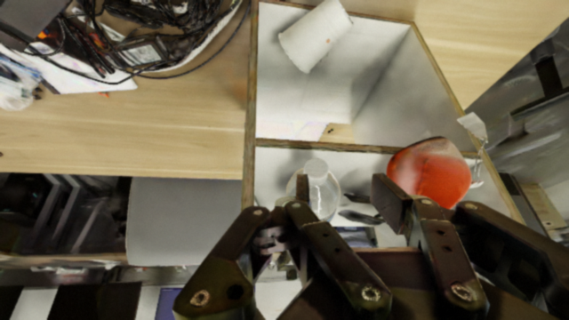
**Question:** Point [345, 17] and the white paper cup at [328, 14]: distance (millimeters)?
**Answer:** 27 mm

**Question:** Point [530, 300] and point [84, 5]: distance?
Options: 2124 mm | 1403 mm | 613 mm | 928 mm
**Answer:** 613 mm

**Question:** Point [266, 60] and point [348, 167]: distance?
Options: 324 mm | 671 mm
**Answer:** 324 mm

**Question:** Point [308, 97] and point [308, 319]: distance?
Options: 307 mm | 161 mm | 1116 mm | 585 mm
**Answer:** 585 mm

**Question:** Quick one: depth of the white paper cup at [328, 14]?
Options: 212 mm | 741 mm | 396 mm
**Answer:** 396 mm

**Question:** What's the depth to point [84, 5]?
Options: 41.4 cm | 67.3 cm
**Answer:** 41.4 cm

